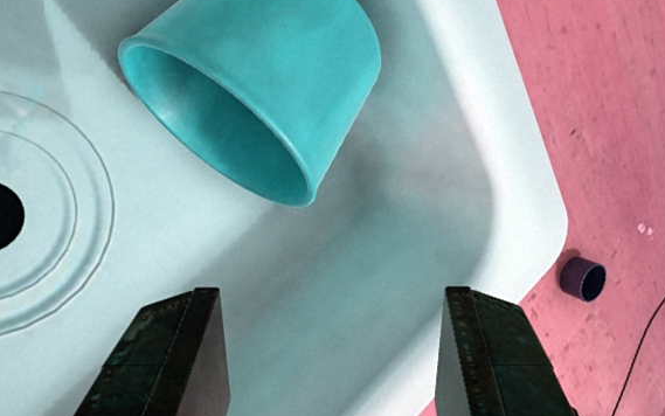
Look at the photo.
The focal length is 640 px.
Input: Depth to the small dark purple cap at x=590, y=274, please. Give it in centimeters.
Output: About 35.3 cm
Input: Depth to the teal cup at x=250, y=73, please. Give it in centimeters.
Output: About 14.0 cm
Input: Depth to the surface at x=18, y=46, please. Give it in centimeters.
Output: About 16.4 cm
Input: Depth to the surface at x=174, y=368, please. Give it in centimeters.
Output: About 9.4 cm
Input: Depth to the surface at x=117, y=207, please. Give it in centimeters.
Output: About 18.8 cm
Input: Depth to the surface at x=255, y=240, please. Give it in centimeters.
Output: About 21.6 cm
Input: The surface at x=312, y=374: more than 10 cm from the lens or not?
Output: Yes
